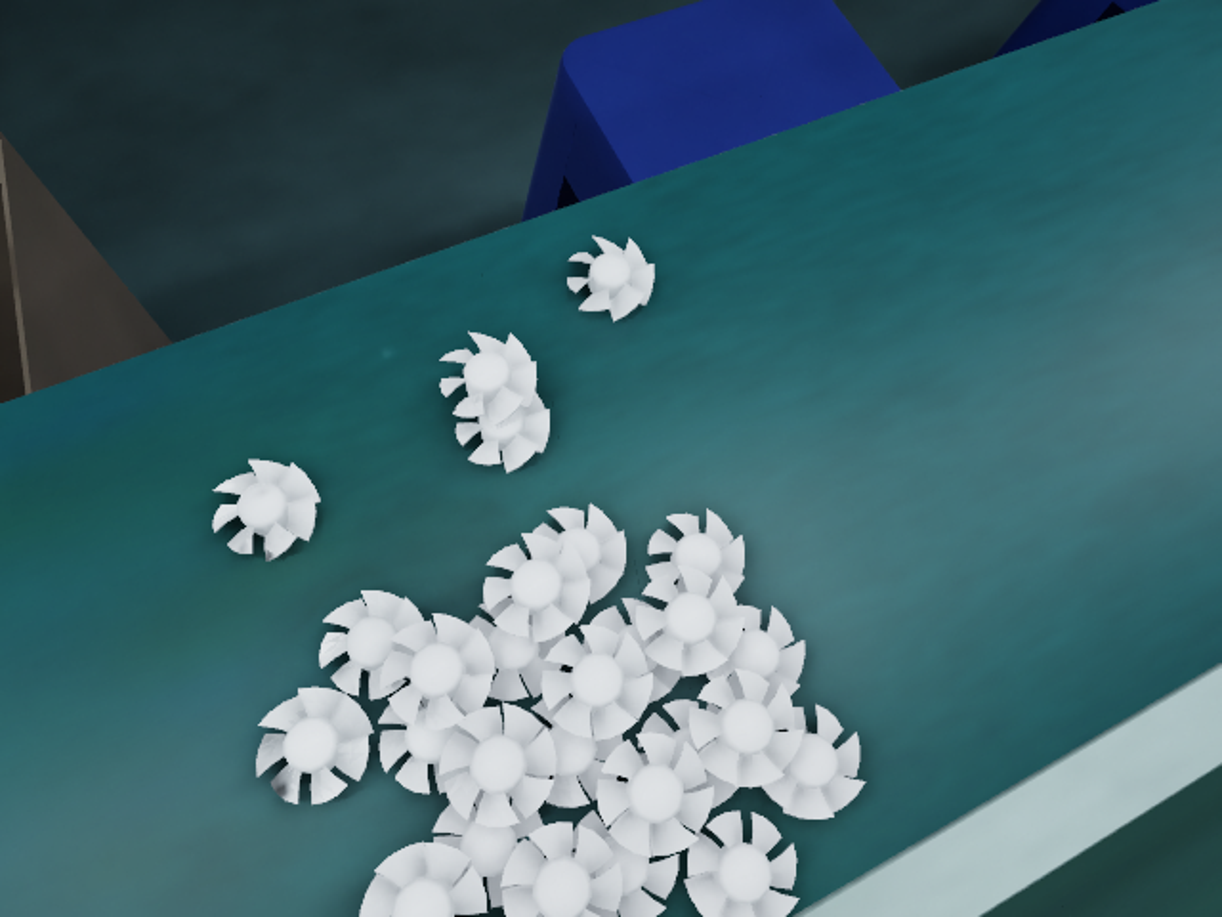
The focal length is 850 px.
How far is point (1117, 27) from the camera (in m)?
0.55
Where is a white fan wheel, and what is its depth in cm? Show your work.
Position in the image: (283, 495)
Opposite edges: (267, 460), (267, 561)
Size in pixels = 561 - 460 = 101 px
Physical size ~ 4.6 cm
Depth = focal length * physical size / size in pixels = 850 * 4.6 / 101 = 38.7 cm
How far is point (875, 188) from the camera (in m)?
0.48
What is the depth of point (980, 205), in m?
0.48
